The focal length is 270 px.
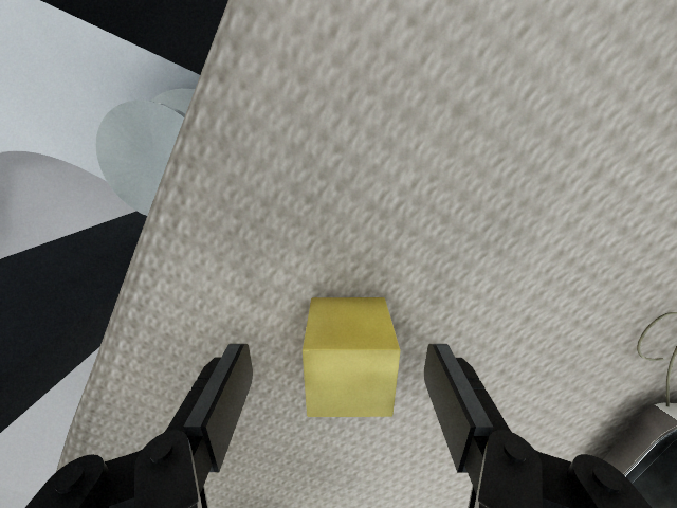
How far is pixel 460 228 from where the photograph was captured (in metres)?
0.116

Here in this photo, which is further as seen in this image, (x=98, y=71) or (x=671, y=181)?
(x=98, y=71)

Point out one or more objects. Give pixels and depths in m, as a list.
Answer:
- yellow cube (346, 382): 0.103 m

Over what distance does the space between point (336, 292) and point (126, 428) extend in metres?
0.166

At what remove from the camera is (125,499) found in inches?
2.54

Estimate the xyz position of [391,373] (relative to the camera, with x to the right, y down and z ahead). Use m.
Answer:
(0.020, 0.045, 0.101)

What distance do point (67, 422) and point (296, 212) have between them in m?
1.752

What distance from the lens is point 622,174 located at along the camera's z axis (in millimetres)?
107

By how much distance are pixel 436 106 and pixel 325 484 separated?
0.244 meters

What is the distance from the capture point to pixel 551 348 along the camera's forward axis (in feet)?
0.468

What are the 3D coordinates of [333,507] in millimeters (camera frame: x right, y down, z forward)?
(-4, 195, 205)

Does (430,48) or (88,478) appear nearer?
(88,478)

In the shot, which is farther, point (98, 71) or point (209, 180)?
point (98, 71)

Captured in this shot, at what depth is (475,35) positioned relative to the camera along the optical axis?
8.9 centimetres

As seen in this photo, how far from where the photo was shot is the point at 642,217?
0.374ft

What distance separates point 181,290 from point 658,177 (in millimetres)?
212

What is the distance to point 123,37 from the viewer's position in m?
0.201

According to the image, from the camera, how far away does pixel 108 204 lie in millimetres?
787
